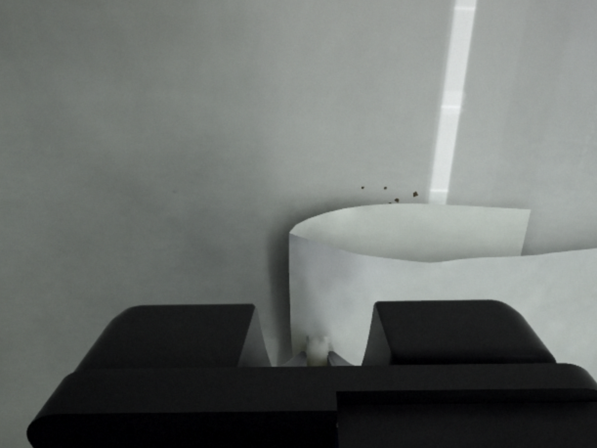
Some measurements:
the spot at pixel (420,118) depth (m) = 0.130
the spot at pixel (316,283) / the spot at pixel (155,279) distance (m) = 0.076
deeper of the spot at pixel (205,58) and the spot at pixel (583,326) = spot at pixel (583,326)
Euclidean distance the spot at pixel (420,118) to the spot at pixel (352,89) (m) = 0.030
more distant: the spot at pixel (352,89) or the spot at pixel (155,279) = spot at pixel (155,279)
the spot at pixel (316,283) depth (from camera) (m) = 0.130
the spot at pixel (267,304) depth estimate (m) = 0.160
